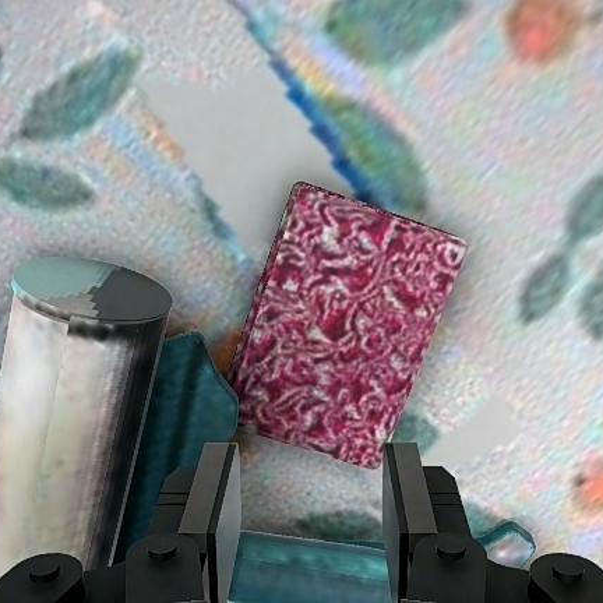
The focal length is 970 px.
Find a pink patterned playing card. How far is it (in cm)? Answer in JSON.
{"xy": [338, 390], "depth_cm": 32.5}
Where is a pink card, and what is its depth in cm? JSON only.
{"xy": [240, 351], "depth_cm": 32.4}
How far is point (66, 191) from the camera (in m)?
0.31
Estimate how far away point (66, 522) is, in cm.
29.7
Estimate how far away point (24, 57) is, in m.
0.30
